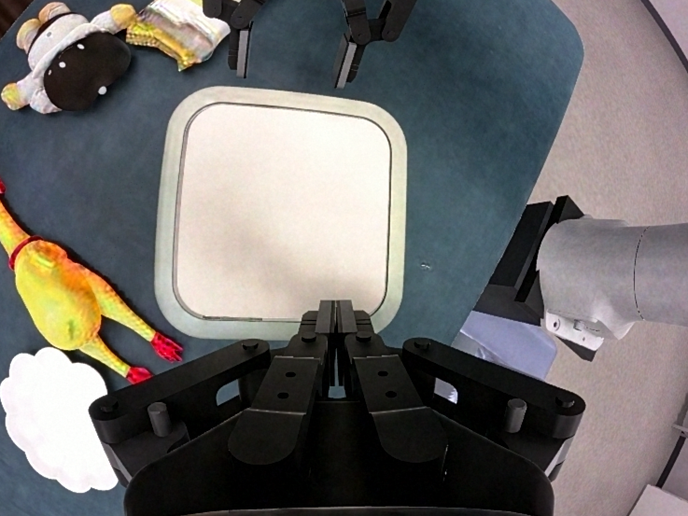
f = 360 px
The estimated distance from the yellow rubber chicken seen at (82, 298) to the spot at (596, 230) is 54.7 centimetres.
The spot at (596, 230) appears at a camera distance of 35.9 centimetres.
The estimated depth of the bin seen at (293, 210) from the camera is 18.6 centimetres.
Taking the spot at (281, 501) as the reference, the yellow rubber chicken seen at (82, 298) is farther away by 19.8 centimetres.
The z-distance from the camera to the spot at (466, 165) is 39.9 centimetres.
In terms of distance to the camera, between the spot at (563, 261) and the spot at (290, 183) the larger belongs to the spot at (563, 261).
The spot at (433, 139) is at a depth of 38.7 centimetres.
